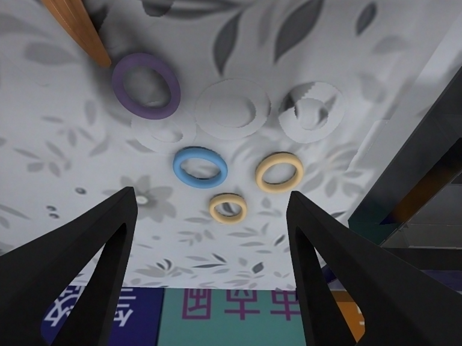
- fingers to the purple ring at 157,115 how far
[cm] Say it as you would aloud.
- Eight centimetres
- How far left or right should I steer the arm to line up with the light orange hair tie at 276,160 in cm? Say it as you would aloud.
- Right by four centimetres
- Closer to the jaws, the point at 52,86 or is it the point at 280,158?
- The point at 280,158
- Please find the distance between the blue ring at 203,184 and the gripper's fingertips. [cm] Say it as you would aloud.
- Ten centimetres
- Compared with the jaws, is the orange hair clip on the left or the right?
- Left
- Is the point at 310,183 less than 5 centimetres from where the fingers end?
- No
